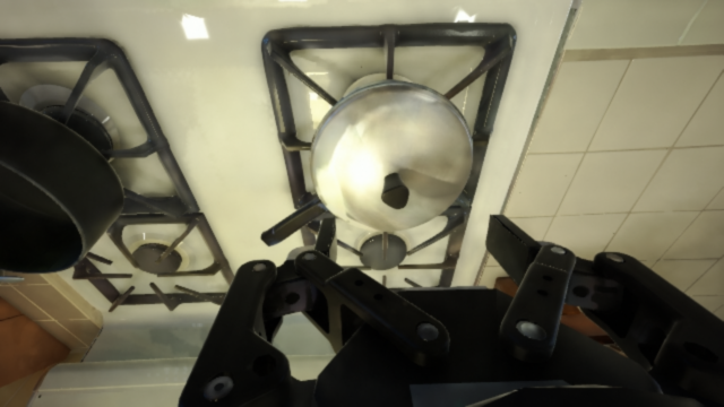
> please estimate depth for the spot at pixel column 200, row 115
13.3 inches
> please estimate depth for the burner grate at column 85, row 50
11.2 inches
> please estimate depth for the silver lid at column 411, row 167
10.3 inches
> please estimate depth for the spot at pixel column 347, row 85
13.1 inches
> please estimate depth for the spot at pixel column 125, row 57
11.5 inches
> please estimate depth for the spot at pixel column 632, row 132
13.7 inches
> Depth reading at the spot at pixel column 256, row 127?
13.6 inches
